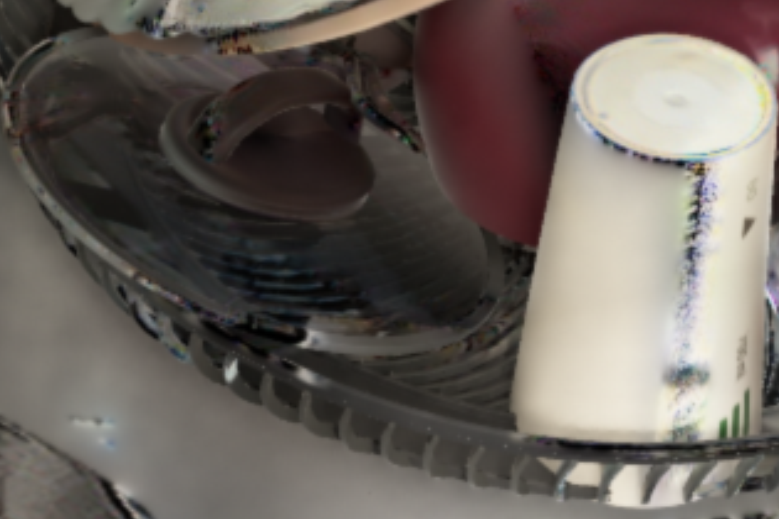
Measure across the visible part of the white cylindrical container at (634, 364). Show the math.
Actual size ≈ 7.3 cm
Opposite edges: (541, 232), (768, 245)
Size in the image = √((768 - 541)² + (245 - 232)²) = 227 px
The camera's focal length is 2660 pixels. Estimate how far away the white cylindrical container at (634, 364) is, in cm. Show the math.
Depth = focal length · actual size / size in the image = 2660 · 7.3 / 227 = 85.5 cm
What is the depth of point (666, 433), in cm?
88.4
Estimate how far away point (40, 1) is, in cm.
107.5
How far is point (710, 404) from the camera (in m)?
0.883
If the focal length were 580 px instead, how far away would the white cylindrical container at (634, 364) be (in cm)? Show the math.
Depth = focal length · actual size / size in the image = 580 · 7.3 / 227 = 18.7 cm
